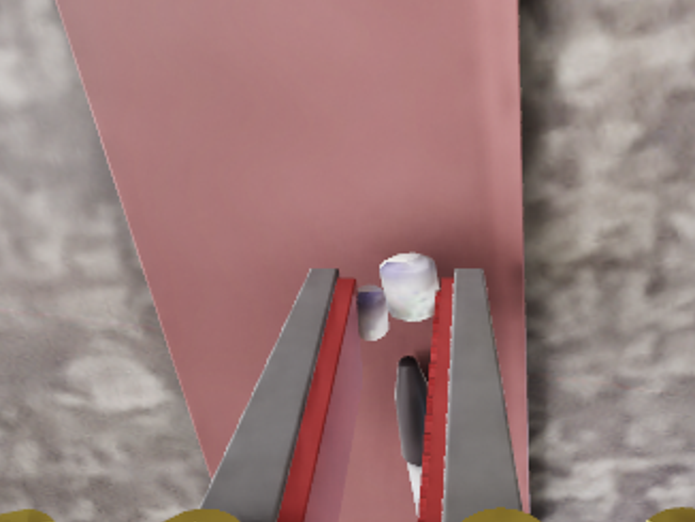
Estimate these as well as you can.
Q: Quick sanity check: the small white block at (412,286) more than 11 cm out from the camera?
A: yes
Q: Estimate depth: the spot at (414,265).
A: about 16.3 cm
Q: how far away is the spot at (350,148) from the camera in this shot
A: about 16.7 cm
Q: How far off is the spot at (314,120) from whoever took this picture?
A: about 16.4 cm
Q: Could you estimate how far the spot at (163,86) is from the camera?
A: about 16.3 cm
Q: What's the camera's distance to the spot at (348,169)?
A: about 17.0 cm
